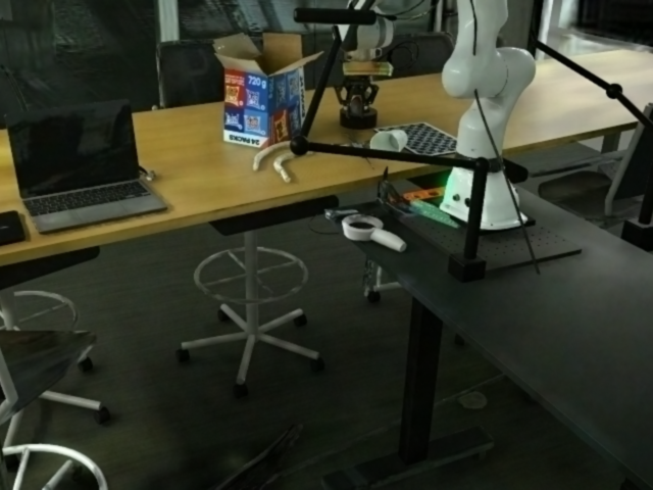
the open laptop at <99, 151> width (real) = 0.31 meters
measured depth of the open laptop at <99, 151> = 1.91 meters
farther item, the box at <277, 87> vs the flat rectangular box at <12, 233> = the box
